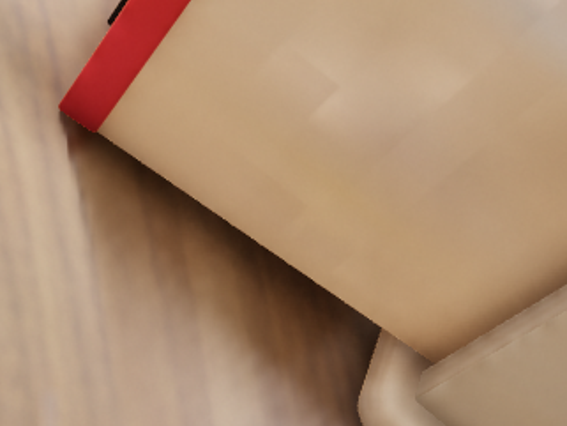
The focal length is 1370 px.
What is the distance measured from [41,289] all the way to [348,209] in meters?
0.062

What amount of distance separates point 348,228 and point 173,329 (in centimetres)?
4.0

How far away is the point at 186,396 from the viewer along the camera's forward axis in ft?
0.853

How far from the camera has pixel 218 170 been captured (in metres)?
0.274

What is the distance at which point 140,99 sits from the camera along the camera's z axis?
0.268m

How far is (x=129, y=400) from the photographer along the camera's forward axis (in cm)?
25.1

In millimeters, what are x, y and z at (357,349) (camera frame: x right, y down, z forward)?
(16, 29, 296)

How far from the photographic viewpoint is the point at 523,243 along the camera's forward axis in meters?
0.263

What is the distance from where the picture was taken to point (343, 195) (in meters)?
0.269

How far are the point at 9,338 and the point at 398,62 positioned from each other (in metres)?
0.084

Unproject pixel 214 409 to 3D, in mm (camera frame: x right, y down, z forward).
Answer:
(-13, 37, 263)

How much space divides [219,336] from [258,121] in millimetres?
44

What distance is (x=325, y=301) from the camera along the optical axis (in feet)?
0.976

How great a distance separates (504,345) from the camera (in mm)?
267

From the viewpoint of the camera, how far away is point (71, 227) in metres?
0.263

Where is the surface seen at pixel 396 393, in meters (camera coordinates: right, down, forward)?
(0.023, 0.036, 0.281)

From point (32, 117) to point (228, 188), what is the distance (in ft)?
0.137

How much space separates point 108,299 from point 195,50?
50 millimetres
